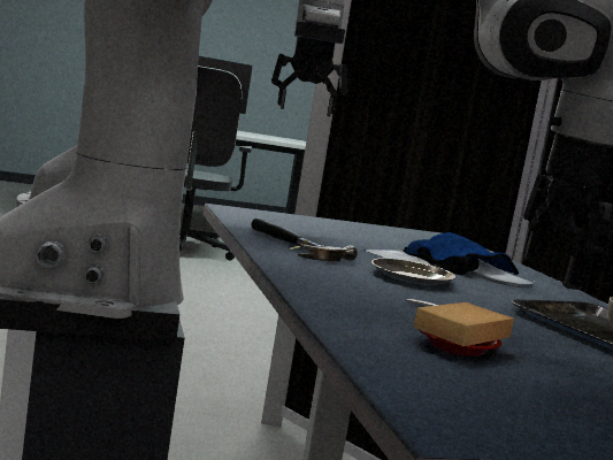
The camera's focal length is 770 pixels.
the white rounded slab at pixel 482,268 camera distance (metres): 1.41
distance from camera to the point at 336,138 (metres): 2.23
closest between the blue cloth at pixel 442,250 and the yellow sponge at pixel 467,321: yellow sponge
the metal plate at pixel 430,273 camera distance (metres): 1.29
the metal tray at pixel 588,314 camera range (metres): 1.19
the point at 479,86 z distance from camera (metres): 1.91
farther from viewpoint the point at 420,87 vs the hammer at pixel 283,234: point at 420,87
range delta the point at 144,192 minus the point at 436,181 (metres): -1.24
